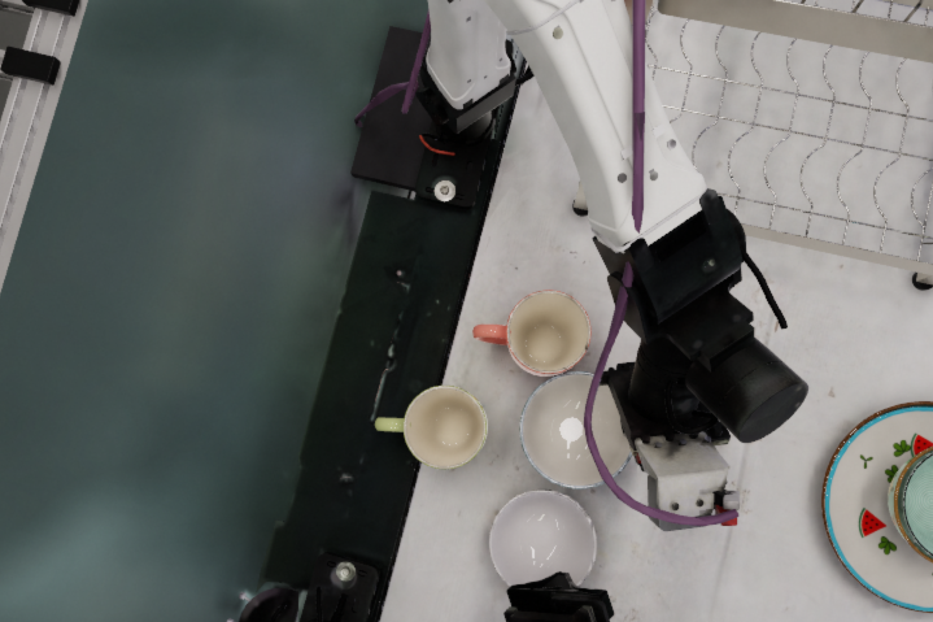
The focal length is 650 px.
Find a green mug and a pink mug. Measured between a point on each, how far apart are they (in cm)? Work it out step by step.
Green mug: at (436, 417), depth: about 72.8 cm
Pink mug: at (554, 346), depth: about 72.6 cm
Gap in the image plane: about 15.5 cm
Depth gap = 72.8 - 72.6 = 0.2 cm
Distance = sqrt(gap in the image plane^2 + depth gap^2) = sqrt(15.5^2 + 0.2^2) = 15.5 cm
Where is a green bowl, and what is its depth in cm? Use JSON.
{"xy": [893, 497], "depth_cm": 62.5}
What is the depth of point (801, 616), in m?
0.696
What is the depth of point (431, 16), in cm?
50.3
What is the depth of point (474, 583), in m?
0.719
